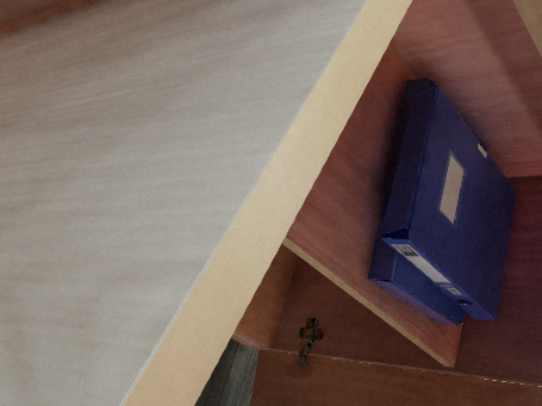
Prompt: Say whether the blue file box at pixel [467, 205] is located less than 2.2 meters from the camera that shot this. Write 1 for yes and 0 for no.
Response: 1

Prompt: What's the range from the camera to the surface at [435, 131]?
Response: 0.909 meters

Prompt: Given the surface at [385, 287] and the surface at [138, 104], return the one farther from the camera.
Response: the surface at [385, 287]

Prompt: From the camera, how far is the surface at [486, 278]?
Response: 1.023 meters

